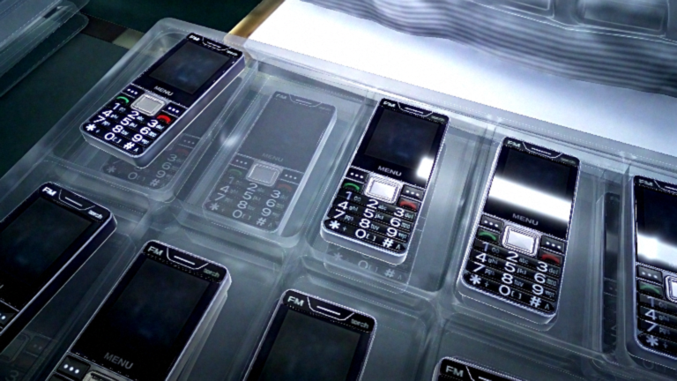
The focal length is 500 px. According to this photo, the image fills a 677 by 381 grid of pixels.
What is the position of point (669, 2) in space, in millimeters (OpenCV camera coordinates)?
(265, -151, 398)

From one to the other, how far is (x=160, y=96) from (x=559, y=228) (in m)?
0.265

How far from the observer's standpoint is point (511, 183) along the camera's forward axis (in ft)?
0.993

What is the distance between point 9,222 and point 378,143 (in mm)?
217

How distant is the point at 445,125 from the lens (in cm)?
33.0

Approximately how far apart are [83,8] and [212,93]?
0.812ft

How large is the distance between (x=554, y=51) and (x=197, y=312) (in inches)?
13.26

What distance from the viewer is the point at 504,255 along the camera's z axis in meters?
0.272

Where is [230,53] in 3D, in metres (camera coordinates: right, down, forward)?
(-0.079, -0.100, 0.364)

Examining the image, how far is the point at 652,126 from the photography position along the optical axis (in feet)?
1.269

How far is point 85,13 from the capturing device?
1.601ft

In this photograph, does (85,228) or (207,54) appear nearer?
(85,228)

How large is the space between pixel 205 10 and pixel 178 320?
0.356 m

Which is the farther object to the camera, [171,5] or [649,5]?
[171,5]

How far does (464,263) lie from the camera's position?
269 millimetres

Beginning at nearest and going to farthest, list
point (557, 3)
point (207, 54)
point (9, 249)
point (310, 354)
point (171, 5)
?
point (310, 354) → point (9, 249) → point (207, 54) → point (557, 3) → point (171, 5)

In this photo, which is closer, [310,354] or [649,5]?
[310,354]

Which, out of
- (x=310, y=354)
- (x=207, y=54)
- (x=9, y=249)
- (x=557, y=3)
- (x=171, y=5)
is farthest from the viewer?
(x=171, y=5)

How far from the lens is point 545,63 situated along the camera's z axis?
1.362 feet

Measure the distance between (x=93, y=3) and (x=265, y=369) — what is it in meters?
0.436

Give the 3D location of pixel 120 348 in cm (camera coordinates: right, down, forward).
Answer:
(-10.3, 7.5, 23.5)

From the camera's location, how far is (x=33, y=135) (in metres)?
0.388

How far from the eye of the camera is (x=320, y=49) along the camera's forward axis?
430mm
